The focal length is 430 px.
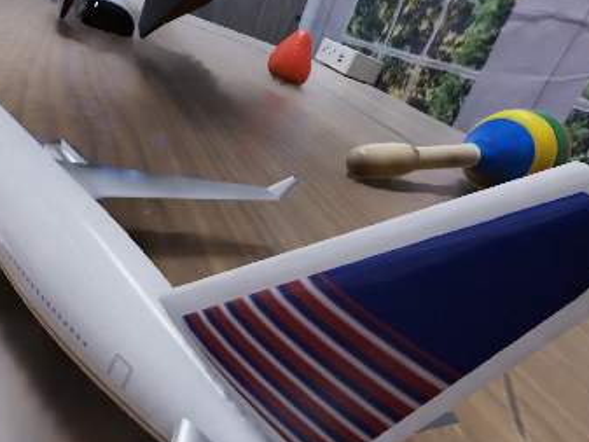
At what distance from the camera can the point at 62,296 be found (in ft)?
0.146

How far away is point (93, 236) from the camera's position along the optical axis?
0.048 metres

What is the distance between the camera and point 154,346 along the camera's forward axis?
0.041 m

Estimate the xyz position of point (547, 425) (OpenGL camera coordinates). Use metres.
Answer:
(0.051, -0.044, -0.101)

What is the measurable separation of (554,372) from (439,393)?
0.115 meters

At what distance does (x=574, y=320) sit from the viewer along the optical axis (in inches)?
1.00

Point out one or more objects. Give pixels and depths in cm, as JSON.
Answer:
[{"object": "power outlet box", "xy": [367, 70], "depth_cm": 86.7}, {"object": "red strawberry", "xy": [287, 67], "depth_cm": 41.7}, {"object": "remote control", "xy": [88, 2], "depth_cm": 29.1}, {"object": "colorful maraca", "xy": [491, 151], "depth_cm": 28.2}, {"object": "white toy airplane", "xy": [324, 366], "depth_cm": 3.3}]

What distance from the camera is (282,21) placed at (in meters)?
2.103

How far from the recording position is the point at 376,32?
0.938 metres

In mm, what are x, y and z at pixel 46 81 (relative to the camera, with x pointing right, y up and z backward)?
(-105, 57, -162)

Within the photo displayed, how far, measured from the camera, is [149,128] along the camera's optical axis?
0.163 metres

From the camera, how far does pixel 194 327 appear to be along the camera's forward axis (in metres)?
0.040
